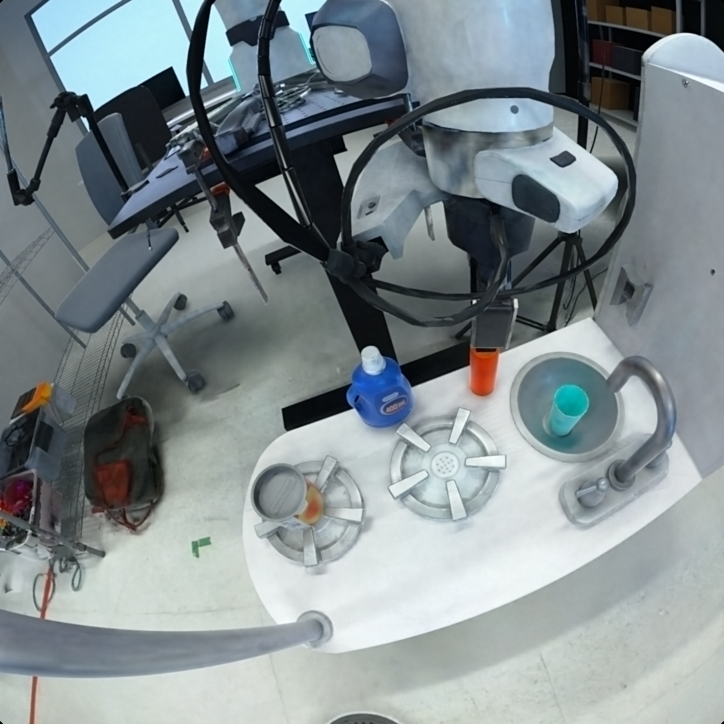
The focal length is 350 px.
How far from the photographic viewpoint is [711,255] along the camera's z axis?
209mm

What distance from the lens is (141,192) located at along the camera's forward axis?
429mm

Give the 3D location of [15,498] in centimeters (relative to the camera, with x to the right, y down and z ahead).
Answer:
(-116.3, 45.7, 70.3)

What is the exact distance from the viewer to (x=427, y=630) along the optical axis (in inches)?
11.42

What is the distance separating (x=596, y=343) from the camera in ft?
1.445

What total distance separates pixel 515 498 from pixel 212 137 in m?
0.420

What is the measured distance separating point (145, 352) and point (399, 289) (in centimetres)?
136.2

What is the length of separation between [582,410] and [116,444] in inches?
50.14

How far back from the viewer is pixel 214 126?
1.359 feet

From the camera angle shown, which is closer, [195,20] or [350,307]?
[195,20]

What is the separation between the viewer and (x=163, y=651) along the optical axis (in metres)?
0.111

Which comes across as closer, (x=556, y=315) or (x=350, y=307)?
(x=350, y=307)

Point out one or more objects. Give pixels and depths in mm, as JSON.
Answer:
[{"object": "office chair", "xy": [92, 295], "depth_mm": 913}, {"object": "blue detergent bottle", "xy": [384, 406], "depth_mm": 406}, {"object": "backpack", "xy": [115, 451], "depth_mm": 961}, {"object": "teal cup", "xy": [570, 413], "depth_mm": 440}]

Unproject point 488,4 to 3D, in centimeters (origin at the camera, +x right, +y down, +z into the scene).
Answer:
(5.8, -16.5, 9.4)

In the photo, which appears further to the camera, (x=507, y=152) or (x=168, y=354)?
(x=168, y=354)

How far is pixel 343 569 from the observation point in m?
0.352

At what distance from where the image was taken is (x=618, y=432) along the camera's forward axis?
35.5cm

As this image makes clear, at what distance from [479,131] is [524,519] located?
1.216ft
